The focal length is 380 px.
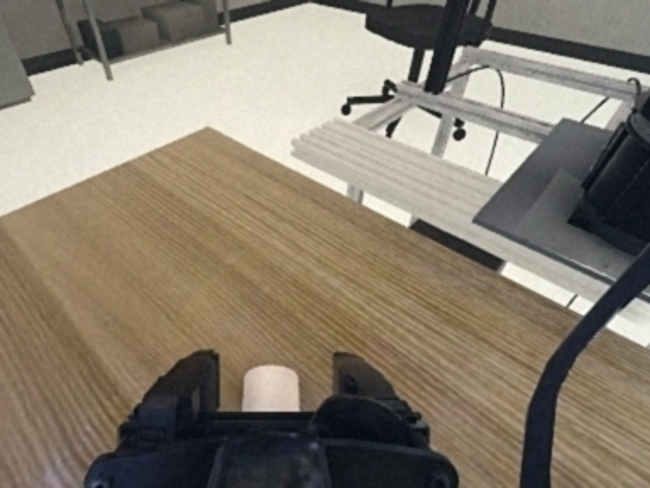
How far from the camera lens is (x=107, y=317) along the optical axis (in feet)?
0.77

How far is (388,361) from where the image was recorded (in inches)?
9.21

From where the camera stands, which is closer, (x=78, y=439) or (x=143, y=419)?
(x=143, y=419)

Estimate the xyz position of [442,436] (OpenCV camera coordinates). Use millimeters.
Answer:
(60, 100, 206)

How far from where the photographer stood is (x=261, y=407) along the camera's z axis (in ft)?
0.58

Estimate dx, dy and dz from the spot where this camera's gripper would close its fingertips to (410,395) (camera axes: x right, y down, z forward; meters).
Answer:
(0.069, 0.026, 0.054)

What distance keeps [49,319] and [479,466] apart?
0.868ft

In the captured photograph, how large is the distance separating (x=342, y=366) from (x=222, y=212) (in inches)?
8.33

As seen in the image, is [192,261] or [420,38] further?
[420,38]

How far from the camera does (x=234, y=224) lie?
0.31m

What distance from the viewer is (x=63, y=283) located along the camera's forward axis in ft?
0.82

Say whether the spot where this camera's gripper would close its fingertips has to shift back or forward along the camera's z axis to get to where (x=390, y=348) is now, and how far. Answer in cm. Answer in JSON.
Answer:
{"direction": "forward", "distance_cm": 7.5}

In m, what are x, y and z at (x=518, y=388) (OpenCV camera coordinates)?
(0.108, 0.082, 0.230)

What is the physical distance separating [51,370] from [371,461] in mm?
202

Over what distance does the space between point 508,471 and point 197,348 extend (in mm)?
177

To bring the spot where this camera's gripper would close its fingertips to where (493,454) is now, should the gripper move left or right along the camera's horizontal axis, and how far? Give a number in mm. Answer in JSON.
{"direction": "right", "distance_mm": 105}

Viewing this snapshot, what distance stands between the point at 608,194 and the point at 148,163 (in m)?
0.39

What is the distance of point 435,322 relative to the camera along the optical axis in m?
0.26

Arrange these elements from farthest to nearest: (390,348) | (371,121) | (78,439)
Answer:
(371,121) > (390,348) > (78,439)

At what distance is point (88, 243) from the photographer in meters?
0.28

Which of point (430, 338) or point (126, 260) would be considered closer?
point (430, 338)

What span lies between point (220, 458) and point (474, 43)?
1877 millimetres

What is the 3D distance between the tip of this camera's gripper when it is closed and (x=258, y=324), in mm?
81

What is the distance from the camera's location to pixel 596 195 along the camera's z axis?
315 mm

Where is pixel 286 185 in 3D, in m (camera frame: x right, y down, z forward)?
(-0.038, -0.055, 0.357)

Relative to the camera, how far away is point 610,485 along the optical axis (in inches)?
7.82

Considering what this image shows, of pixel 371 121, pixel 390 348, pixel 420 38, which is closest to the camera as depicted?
pixel 390 348
